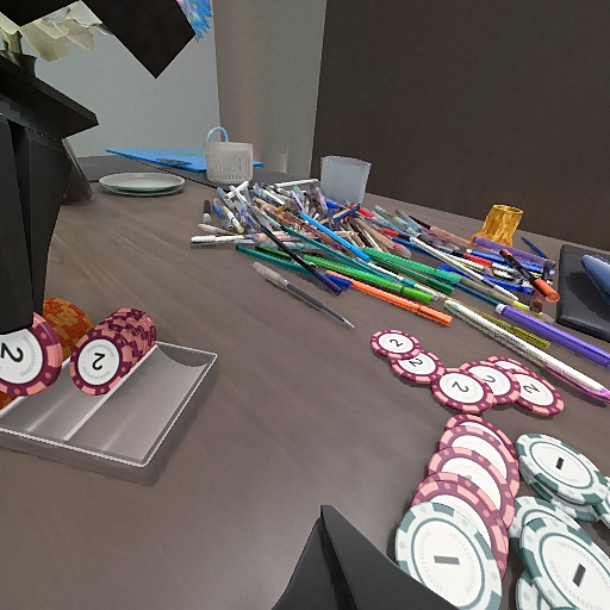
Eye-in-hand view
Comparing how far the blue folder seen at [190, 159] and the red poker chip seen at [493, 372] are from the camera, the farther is the blue folder.
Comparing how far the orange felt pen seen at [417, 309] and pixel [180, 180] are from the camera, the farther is pixel [180, 180].
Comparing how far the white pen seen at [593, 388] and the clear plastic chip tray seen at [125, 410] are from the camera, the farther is the white pen.
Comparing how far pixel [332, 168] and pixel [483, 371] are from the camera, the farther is pixel [332, 168].
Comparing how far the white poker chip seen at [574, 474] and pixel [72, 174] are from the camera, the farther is pixel [72, 174].
